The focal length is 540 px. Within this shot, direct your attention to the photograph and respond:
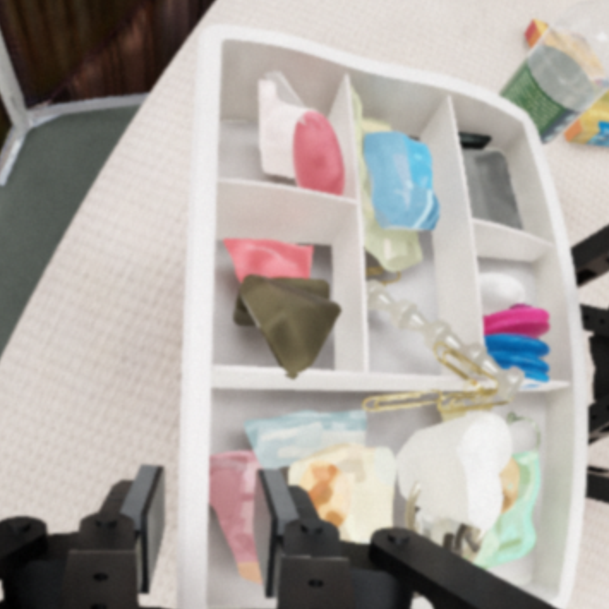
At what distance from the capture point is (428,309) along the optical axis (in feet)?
0.705

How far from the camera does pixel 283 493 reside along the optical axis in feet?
0.429

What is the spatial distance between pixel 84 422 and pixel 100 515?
0.279 metres

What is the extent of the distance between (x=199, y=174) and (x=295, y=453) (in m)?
0.094

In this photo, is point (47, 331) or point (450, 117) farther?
point (47, 331)

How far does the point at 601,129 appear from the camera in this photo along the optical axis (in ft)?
1.573

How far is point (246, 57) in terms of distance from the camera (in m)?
0.182

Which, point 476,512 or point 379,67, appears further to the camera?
point 379,67

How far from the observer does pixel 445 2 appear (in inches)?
20.74

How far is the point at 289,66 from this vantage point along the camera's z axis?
0.188 metres

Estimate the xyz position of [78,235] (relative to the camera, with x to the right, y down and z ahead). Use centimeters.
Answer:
(-17.4, -5.6, 38.9)

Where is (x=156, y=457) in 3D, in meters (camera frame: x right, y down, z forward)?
(-0.103, 0.108, 0.357)

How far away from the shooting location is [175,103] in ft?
1.421

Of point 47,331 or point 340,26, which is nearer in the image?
point 47,331

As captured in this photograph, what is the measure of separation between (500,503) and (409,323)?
6.9 cm

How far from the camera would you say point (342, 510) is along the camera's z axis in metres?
0.159

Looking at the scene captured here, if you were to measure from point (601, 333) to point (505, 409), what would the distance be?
67 millimetres
